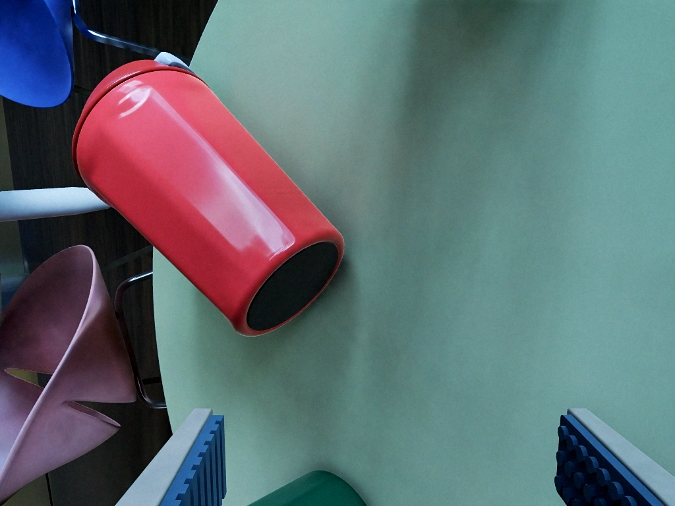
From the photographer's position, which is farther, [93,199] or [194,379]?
[93,199]

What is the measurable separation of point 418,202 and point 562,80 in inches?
2.85

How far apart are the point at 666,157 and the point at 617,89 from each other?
26 mm

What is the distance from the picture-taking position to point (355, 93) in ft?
0.731

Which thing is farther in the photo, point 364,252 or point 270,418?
point 270,418

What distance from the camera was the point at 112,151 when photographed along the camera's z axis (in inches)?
8.85

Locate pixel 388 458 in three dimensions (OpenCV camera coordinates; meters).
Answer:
(0.026, 0.106, 0.246)

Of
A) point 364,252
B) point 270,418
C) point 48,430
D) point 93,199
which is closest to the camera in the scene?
point 364,252

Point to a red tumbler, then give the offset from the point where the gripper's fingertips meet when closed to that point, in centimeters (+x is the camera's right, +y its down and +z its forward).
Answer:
[203, 220], offset (-6.9, -5.8, 8.2)

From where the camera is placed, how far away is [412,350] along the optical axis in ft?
0.737

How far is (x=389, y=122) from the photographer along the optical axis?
212 mm

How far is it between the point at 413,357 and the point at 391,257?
4.8 centimetres

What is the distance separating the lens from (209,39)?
0.954 ft

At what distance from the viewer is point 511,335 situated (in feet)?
0.623

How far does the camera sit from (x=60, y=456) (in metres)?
1.008

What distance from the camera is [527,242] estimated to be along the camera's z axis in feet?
0.589

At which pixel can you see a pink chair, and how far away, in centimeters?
(71, 286), 129.4 centimeters

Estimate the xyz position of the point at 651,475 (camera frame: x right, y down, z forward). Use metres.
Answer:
(0.055, 0.039, 0.083)

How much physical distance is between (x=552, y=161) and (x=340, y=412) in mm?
172
